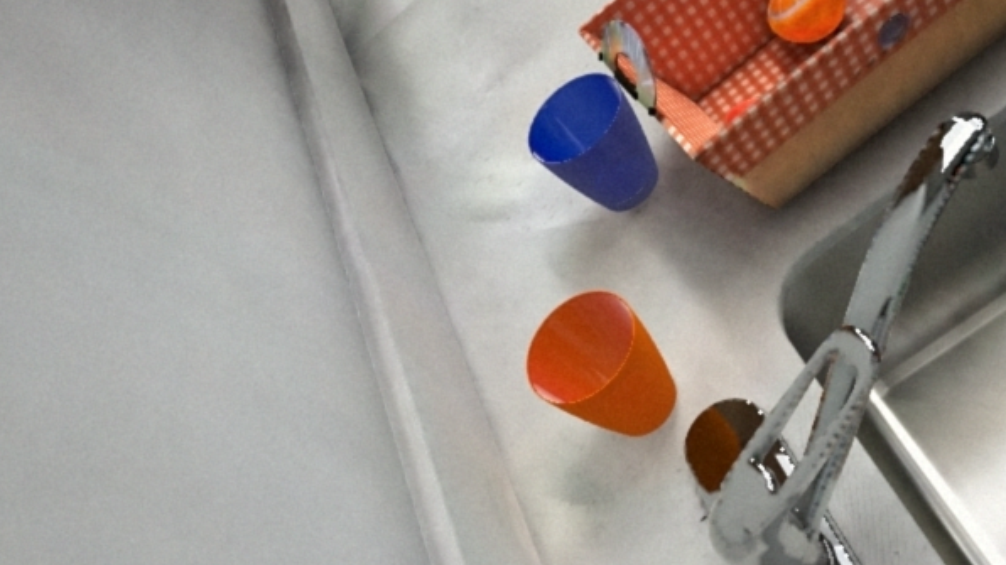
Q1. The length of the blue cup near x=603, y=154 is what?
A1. 100 mm

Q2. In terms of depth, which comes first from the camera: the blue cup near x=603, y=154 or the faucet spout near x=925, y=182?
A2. the faucet spout

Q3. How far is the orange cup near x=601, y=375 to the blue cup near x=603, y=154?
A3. 152 mm

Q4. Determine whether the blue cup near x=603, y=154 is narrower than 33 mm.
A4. no

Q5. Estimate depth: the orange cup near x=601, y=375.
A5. 668 mm

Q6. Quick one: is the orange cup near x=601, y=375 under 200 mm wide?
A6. yes

